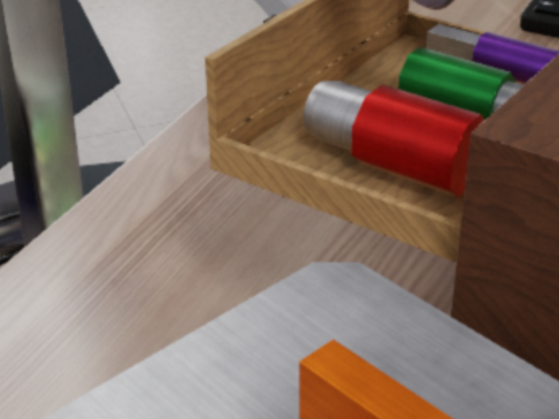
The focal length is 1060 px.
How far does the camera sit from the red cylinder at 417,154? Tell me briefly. The distance between the lens and the red cylinder at 417,154 is 36.4 cm.
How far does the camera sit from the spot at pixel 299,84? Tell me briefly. The distance between the lens and the spot at pixel 299,84 is 42.4 cm.
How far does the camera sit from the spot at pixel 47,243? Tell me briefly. The distance between the lens and the spot at pixel 47,243 is 48.6 cm.
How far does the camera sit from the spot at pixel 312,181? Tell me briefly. The distance between the lens and the spot at pixel 312,181 is 36.9 cm.
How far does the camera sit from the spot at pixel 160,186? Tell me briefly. The distance between the lens and the spot at pixel 160,186 is 52.4 cm.
